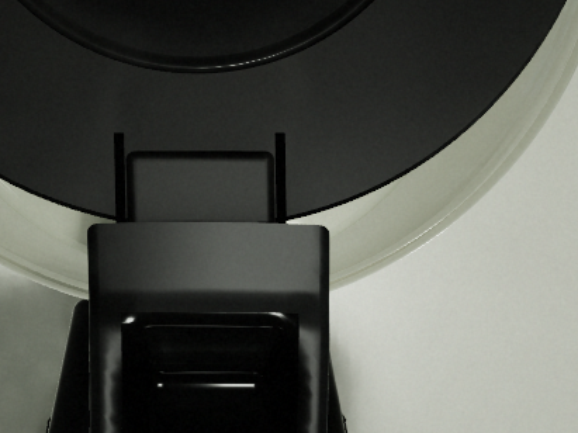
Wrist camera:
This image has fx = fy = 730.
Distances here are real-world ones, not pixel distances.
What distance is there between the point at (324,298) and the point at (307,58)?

around 2.7 centimetres

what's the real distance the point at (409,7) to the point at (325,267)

around 3.1 centimetres

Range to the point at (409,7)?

around 8.5 centimetres

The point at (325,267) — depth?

around 8.2 centimetres

